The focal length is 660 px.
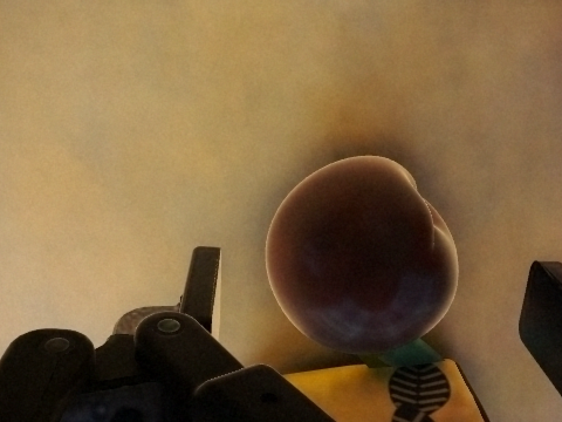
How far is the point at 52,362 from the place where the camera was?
0.10m

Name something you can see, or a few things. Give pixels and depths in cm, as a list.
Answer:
- dark purple plum (384, 246): 15.9 cm

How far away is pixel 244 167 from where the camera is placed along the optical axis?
205 millimetres

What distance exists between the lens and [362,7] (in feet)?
0.62

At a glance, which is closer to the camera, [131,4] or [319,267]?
[319,267]

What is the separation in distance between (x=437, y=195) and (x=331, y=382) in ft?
0.23

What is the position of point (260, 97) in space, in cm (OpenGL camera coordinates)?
(-0.6, 3.4, -19.8)

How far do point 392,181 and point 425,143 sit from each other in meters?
0.04

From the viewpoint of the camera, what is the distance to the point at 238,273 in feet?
0.71

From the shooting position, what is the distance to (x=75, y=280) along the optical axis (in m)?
0.22

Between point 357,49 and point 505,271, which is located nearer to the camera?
point 357,49

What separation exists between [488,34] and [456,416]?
0.369 ft

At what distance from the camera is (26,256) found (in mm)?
213

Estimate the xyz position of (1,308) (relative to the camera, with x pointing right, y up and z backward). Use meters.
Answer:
(-0.094, -0.033, -0.219)

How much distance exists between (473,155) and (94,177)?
0.387ft

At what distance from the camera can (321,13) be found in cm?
19.0

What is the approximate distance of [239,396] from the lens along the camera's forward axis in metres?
0.09
